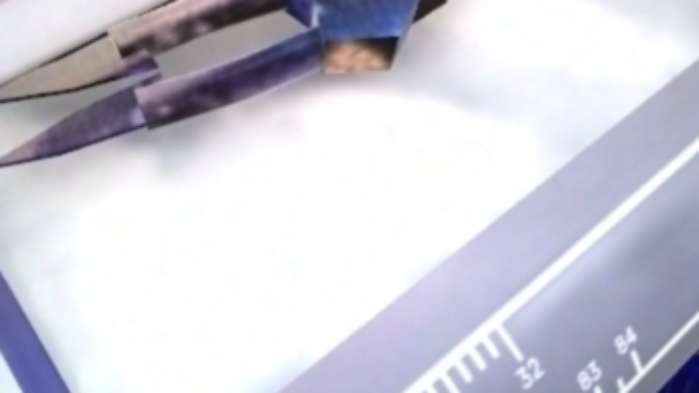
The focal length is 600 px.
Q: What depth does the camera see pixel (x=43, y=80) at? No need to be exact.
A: Measured from the camera, pixel (x=43, y=80) is 4 inches away.
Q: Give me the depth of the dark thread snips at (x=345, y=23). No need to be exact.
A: The image puts the dark thread snips at (x=345, y=23) at a depth of 4 inches.
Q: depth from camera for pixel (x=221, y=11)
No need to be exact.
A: The z-distance from the camera to pixel (x=221, y=11) is 4 inches.
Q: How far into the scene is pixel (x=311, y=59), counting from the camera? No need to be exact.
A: The camera is separated from pixel (x=311, y=59) by 4 inches.
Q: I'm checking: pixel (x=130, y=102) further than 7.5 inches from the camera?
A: No.
